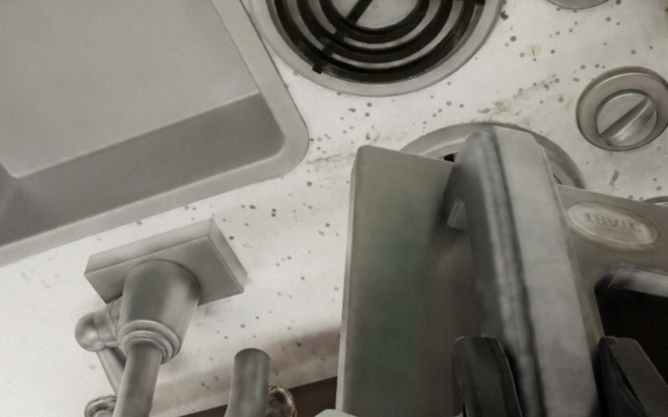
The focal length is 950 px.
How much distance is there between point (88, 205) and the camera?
1.980 feet

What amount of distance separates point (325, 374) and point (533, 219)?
50.5 centimetres

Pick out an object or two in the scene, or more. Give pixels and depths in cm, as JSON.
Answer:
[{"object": "tap spout", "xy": [245, 411], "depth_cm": 46.2}, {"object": "hob knob", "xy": [619, 115], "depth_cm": 51.9}]

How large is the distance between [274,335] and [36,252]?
16.7 centimetres

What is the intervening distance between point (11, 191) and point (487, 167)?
517 mm

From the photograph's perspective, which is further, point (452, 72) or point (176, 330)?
point (176, 330)

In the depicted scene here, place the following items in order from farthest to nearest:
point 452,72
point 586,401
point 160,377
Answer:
1. point 160,377
2. point 452,72
3. point 586,401

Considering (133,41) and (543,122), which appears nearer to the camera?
(543,122)

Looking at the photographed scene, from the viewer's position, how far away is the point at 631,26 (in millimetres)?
499

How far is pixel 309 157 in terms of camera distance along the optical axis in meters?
0.561

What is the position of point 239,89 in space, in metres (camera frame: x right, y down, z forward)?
(-0.061, -0.077, 0.611)

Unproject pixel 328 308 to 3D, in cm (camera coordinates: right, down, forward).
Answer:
(-0.3, 6.7, 63.5)

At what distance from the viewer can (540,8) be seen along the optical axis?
495mm

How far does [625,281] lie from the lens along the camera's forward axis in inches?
9.41

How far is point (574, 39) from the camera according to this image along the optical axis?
0.505m

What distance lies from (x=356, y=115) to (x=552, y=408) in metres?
0.402

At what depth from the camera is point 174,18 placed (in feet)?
1.910

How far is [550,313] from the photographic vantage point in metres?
0.164
